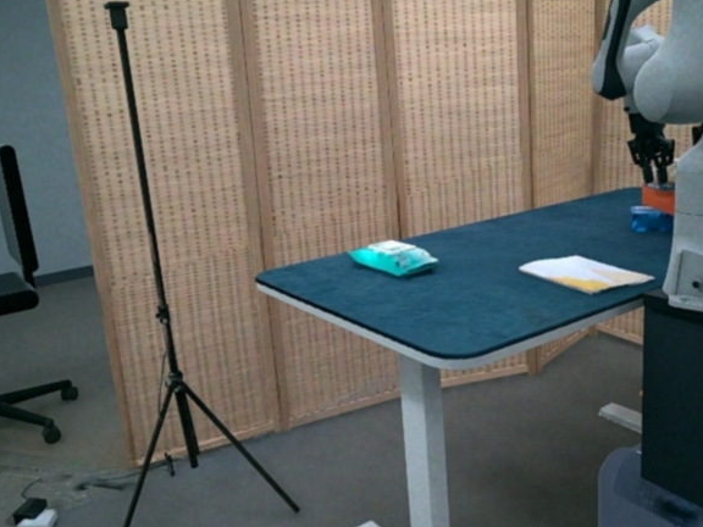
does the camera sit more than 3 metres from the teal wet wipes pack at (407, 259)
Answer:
No.
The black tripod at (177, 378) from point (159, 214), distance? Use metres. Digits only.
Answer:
0.50
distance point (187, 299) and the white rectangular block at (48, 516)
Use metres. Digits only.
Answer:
0.73
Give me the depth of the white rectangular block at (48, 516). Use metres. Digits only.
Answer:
1.96
